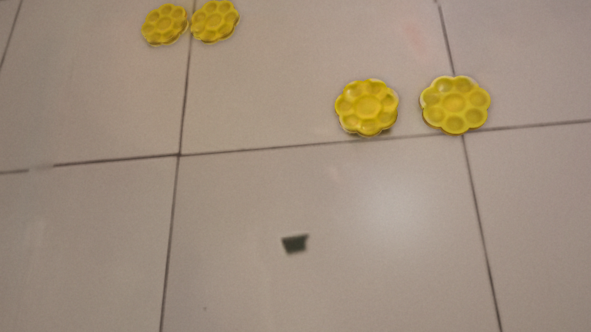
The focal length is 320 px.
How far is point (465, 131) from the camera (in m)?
0.428
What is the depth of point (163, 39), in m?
0.580
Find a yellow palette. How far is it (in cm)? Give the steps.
Location: (169, 18)
Endpoints: (147, 41), (182, 7)
Apparent size = √((182 - 147)² + (41 - 7)²) = 49 px
True size ≈ 9.1 cm
Distance = focal length × true size / apparent size = 320 × 9.1 / 49 = 59.4 cm
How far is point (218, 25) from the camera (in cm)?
56.5
